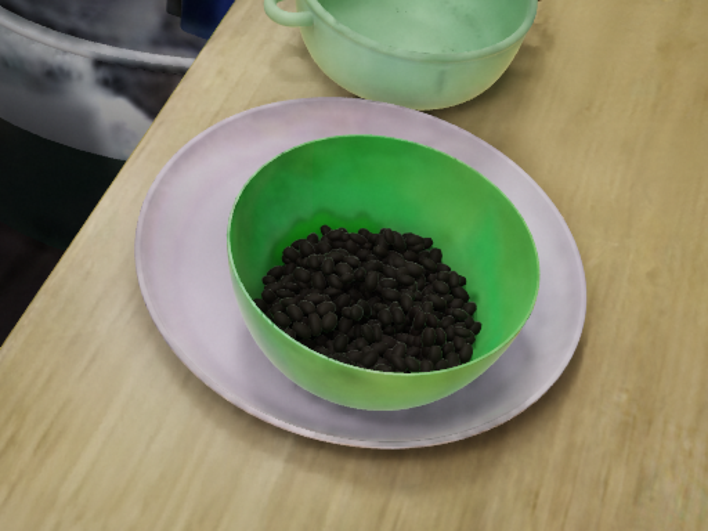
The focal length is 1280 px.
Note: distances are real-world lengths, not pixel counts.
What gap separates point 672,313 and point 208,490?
0.290 metres

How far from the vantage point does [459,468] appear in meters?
0.638

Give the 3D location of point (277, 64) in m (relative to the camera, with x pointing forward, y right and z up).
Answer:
(0.816, -0.049, 0.128)

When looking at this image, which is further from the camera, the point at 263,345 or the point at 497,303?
the point at 497,303

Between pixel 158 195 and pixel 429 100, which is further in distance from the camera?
pixel 429 100

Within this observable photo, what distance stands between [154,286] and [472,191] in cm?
17.4

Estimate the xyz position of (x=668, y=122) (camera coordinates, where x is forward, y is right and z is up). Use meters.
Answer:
(0.840, 0.206, 0.094)

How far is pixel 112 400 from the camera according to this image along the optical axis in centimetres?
63.2

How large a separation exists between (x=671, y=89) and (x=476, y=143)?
0.586ft

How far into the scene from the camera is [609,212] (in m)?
0.776

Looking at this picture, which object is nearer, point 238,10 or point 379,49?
point 379,49

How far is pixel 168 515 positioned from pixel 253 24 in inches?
14.42

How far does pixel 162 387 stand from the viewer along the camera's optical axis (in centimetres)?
64.1

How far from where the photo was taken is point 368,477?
0.626 m

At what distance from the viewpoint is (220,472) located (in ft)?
2.017

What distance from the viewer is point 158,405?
63.4 cm

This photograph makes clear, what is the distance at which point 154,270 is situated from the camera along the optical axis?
673 millimetres
